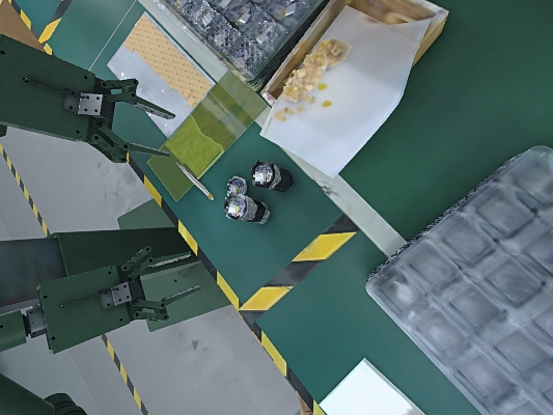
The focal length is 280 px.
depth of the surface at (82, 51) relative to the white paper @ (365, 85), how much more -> 29.8 cm.
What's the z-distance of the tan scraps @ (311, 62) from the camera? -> 49.5 cm, roughly.
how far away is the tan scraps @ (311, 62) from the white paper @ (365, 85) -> approx 10.9 cm
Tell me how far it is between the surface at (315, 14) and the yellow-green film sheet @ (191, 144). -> Approximately 36.2 cm.
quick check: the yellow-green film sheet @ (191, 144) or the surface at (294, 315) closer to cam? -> The surface at (294, 315) sits closer.
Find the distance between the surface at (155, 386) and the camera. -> Close to 155.1 cm.
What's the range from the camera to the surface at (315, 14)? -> Close to 51.5 cm.
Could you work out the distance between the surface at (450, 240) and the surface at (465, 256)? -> Just about 2.9 cm.
